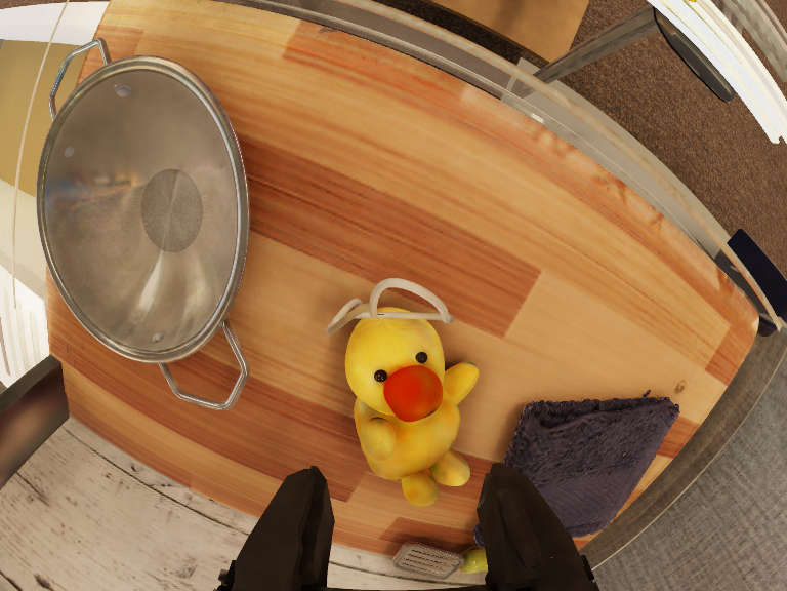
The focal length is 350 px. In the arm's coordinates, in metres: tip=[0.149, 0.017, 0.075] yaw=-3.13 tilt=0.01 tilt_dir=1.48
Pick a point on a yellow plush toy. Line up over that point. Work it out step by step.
Yellow plush toy: at (385, 362)
Spot straight below the gripper: (406, 463)
Gap right in the picture ≈ -0.008 m
Gap up in the picture ≈ 0.042 m
Picture right, in the arm's axes = (cos(yaw), sin(yaw)) = (cos(-3.13), sin(-3.13)) = (-1.000, -0.012)
Picture up, in the arm's axes = (-sin(yaw), cos(yaw)) = (0.012, -1.000)
Move = gap right × picture right + gap up × picture up = -0.008 × (-1.000, -0.012) + 0.042 × (0.012, -1.000) = (0.009, -0.042) m
Target = tip + move = (0.149, 0.017) + (0.009, -0.042) = (0.158, -0.025) m
Distance to move = √(0.009² + (-0.042)²) = 0.043 m
Lined up before the move (within 0.02 m)? 0.043 ≥ 0.02, so no
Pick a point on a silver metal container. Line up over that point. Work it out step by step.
Silver metal container: at (115, 148)
Spot straight below the gripper: (406, 463)
Gap right in the picture ≈ -0.110 m
Gap up in the picture ≈ 0.115 m
Picture right, in the arm's axes = (cos(yaw), sin(yaw)) = (cos(-3.13), sin(-3.13)) = (-1.000, -0.012)
Picture up, in the arm's axes = (-sin(yaw), cos(yaw)) = (0.012, -1.000)
Move = gap right × picture right + gap up × picture up = -0.110 × (-1.000, -0.012) + 0.115 × (0.012, -1.000) = (0.111, -0.114) m
Target = tip + move = (0.149, 0.017) + (0.111, -0.114) = (0.260, -0.097) m
Distance to move = √(0.111² + (-0.114)²) = 0.159 m
Lined up before the move (within 0.02 m)? 0.159 ≥ 0.02, so no
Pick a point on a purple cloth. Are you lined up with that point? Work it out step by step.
Purple cloth: at (571, 477)
Spot straight below the gripper: (406, 463)
Gap right in the picture ≈ 0.088 m
Gap up in the picture ≈ -0.047 m
Picture right, in the arm's axes = (cos(yaw), sin(yaw)) = (cos(-3.13), sin(-3.13)) = (-1.000, -0.012)
Picture up, in the arm's axes = (-sin(yaw), cos(yaw)) = (0.012, -1.000)
Move = gap right × picture right + gap up × picture up = 0.088 × (-1.000, -0.012) + (-0.047) × (0.012, -1.000) = (-0.089, 0.046) m
Target = tip + move = (0.149, 0.017) + (-0.089, 0.046) = (0.060, 0.063) m
Distance to move = √((-0.089)² + 0.046²) = 0.100 m
Lined up (within 0.02 m)? 0.100 ≥ 0.02, so no
